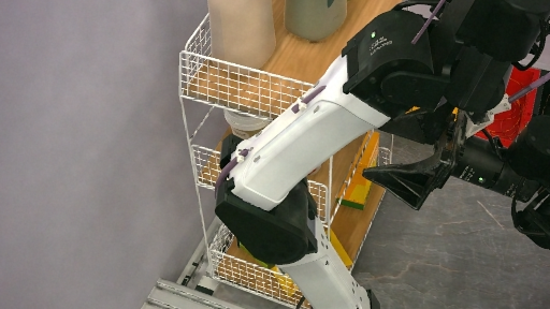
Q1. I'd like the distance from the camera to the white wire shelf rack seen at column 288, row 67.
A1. 96.6 centimeters

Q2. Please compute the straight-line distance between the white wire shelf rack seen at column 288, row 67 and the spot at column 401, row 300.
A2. 45.2 centimeters

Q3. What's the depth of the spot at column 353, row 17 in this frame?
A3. 102.5 centimeters

